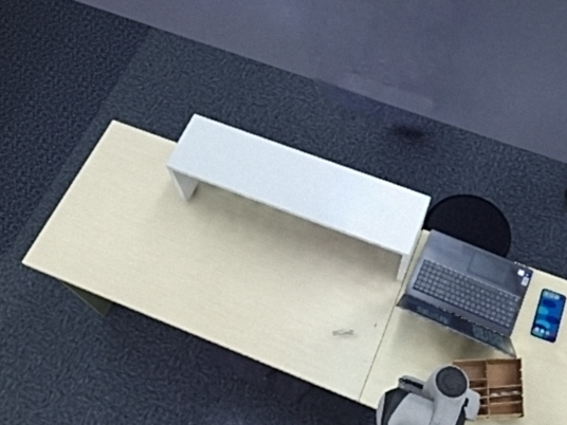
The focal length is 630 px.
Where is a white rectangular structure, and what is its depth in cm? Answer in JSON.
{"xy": [236, 162], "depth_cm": 196.1}
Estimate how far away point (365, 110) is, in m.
3.21
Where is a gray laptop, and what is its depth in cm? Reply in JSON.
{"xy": [464, 290], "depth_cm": 203.5}
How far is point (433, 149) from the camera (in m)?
3.11
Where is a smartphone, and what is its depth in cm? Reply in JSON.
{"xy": [545, 318], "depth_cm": 199.5}
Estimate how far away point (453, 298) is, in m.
2.02
